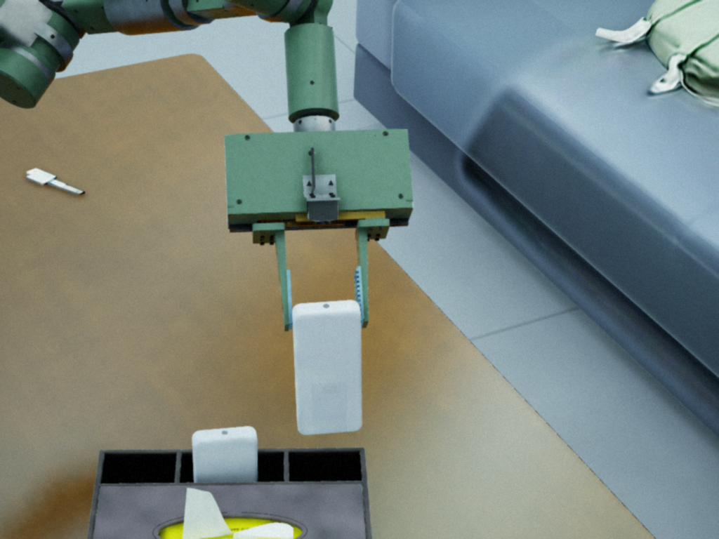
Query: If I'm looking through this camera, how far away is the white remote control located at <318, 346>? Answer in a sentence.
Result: The camera sees the white remote control located at <318, 346> at a depth of 1.19m.
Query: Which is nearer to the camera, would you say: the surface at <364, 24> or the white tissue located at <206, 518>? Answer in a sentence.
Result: For the surface at <364, 24> versus the white tissue located at <206, 518>, closer to the camera is the white tissue located at <206, 518>.
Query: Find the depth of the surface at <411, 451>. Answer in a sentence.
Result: The range from the camera to the surface at <411, 451> is 1.44m.
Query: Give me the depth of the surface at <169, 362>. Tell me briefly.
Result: From the lens, the surface at <169, 362> is about 1.54m away.
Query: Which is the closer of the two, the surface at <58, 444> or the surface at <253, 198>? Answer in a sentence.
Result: Comparing the surface at <58, 444> with the surface at <253, 198>, the nearer to the camera is the surface at <253, 198>.
